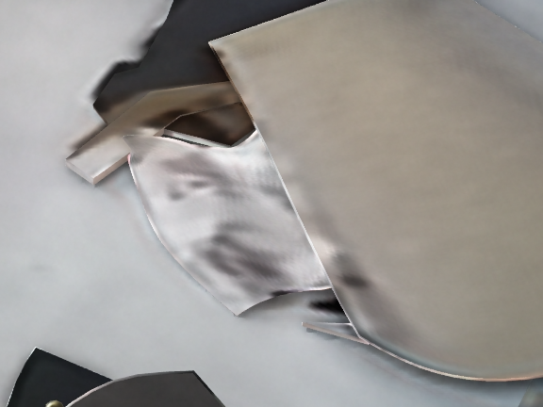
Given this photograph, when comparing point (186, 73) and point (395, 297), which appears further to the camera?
point (186, 73)

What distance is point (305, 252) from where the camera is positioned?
1048 millimetres

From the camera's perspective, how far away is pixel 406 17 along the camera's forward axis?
1198 millimetres

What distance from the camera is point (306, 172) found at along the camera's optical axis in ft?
3.553

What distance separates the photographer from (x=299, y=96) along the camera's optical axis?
3.706 ft

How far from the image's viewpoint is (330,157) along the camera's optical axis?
1094mm

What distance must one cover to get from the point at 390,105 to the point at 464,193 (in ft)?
0.351

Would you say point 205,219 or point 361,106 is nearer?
point 205,219

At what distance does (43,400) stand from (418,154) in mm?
380

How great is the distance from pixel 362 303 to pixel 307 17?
303mm

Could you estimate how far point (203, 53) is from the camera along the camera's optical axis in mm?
1162

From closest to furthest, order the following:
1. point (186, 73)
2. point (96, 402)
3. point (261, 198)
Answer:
point (96, 402), point (261, 198), point (186, 73)

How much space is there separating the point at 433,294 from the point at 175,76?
305 millimetres

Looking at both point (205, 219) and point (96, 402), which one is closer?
point (96, 402)

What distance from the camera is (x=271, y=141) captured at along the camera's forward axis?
109.9 centimetres

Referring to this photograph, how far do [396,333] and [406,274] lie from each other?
0.054 metres

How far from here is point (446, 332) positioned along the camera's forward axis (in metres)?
1.015

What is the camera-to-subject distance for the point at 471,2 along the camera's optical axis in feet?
4.006

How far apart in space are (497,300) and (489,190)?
0.105 m

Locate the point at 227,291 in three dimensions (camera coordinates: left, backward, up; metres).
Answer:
(0.035, -1.032, -0.071)

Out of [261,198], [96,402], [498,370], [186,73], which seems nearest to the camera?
[96,402]

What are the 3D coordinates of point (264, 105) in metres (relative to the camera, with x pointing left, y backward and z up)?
(0.006, -1.122, 0.086)

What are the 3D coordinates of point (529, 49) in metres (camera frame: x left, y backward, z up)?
(-0.238, -1.192, 0.142)
